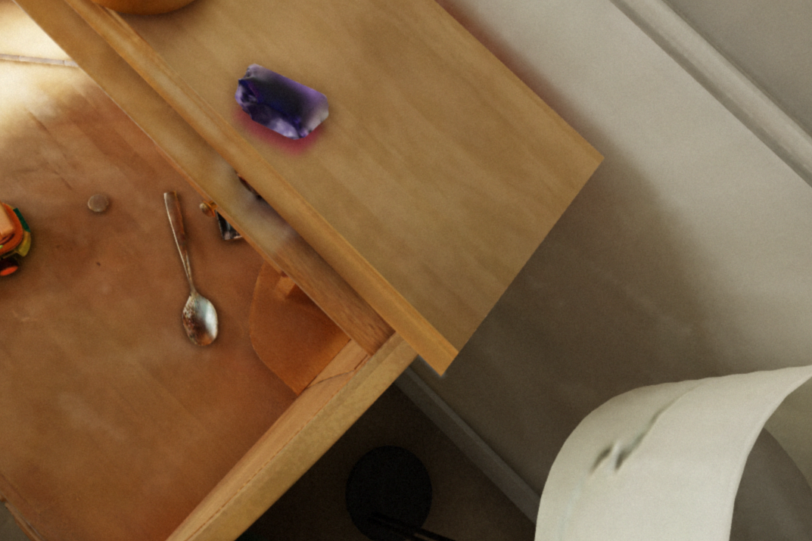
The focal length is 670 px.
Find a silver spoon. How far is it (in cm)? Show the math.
Pixel: (200, 312)
Opposite edges: (168, 192), (206, 344)
Apparent size = sqrt((206 - 168)^2 + (344 - 192)^2) = 157 px
Physical size ≈ 20.7 cm
Distance = focal length * physical size / apparent size = 670 * 20.7 / 157 = 88.3 cm
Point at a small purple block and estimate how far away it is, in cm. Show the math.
Pixel: (261, 84)
Opposite edges: (237, 85), (321, 122)
Apparent size = sqrt((321 - 237)^2 + (122 - 85)^2) = 92 px
Physical size ≈ 6.6 cm
Distance = focal length * physical size / apparent size = 670 * 6.6 / 92 = 48.1 cm
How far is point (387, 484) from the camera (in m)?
1.493
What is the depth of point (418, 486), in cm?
150.9
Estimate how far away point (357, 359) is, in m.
0.581
